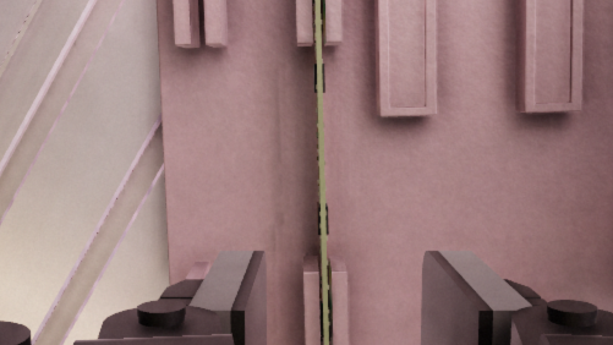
Say the depth of the green memory module seen at (321, 83). Give it in millimetres.
260
Work out how far the point at (575, 34) is from the camera's viewpoint. Give it in millimetres.
272
600 mm: is the point at (114, 50) farther than that from the camera? Yes or no?
no
is the camera less than 610 mm away from the point at (127, 11)
Yes or no?
yes
